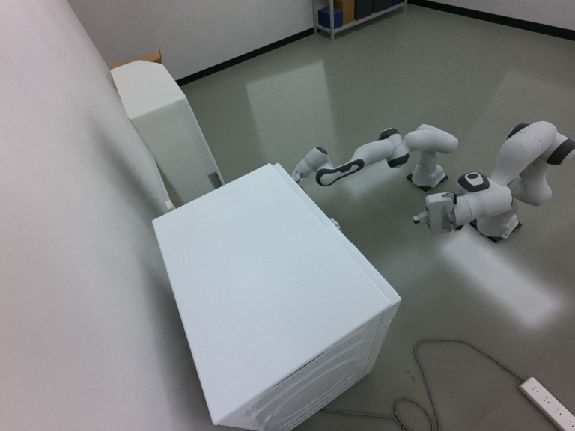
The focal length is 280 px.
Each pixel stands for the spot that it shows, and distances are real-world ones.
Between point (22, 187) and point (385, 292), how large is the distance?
0.758 m

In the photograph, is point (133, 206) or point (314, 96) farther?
point (314, 96)

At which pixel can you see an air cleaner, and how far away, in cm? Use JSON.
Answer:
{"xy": [184, 148], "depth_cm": 105.4}

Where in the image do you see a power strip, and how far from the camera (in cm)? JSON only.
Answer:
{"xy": [567, 419], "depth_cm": 105.3}

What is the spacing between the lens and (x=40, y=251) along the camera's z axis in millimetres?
470

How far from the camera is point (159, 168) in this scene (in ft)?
8.147

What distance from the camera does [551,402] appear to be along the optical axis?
1088 millimetres

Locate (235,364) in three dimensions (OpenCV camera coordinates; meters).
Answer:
(-0.108, 0.309, 0.583)

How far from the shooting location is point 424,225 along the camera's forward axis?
5.601ft

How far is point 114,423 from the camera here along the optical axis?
1.408ft

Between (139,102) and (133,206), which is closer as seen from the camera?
(139,102)

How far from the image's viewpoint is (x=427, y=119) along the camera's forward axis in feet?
7.687

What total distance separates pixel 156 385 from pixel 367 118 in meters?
2.448

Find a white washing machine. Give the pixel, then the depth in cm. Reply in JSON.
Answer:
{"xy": [291, 312], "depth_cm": 63.3}

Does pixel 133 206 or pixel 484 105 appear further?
pixel 484 105

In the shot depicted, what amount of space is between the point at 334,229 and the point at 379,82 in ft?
8.516

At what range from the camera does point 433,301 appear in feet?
4.659

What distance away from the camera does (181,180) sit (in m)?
1.136

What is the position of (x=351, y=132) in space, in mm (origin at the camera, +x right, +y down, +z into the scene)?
(546, -712, 2393)

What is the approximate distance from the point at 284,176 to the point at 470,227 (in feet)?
4.314
